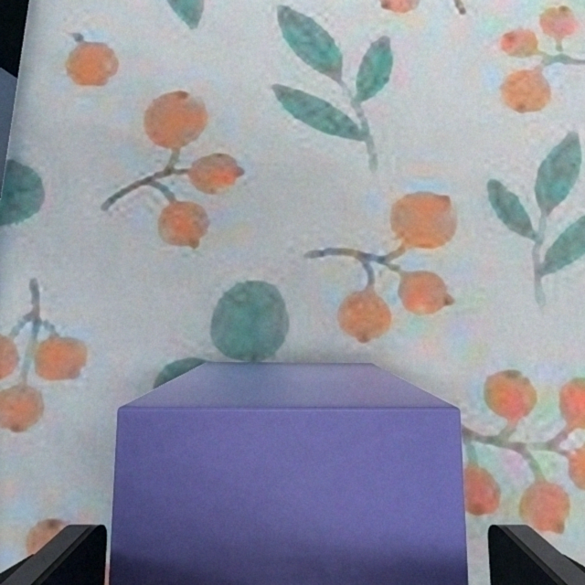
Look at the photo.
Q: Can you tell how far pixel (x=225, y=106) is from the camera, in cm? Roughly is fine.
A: around 15 centimetres
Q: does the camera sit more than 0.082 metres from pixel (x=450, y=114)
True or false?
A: true
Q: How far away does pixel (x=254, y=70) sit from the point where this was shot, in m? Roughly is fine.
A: around 0.15 metres
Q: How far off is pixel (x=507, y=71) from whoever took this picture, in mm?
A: around 147 millimetres
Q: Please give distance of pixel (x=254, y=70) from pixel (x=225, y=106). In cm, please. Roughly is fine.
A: around 2 centimetres
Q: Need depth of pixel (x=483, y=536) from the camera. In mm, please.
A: around 128 millimetres
